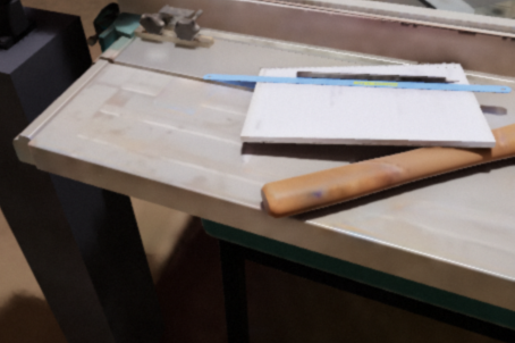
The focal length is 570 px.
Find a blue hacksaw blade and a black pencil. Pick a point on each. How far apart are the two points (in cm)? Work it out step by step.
Blue hacksaw blade: pixel (427, 86), depth ≈ 54.4 cm
Black pencil: pixel (300, 74), depth ≈ 58.6 cm
Gap across the image ≈ 11.7 cm
Depth gap = 58.6 - 54.4 = 4.2 cm
Distance = √(gap across the image² + depth gap²) = √(11.7² + 4.2²) = 12.4 cm
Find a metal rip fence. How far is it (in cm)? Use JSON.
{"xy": [340, 25], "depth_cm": 61.8}
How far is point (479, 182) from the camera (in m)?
0.47
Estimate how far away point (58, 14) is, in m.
0.76
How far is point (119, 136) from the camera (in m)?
0.56
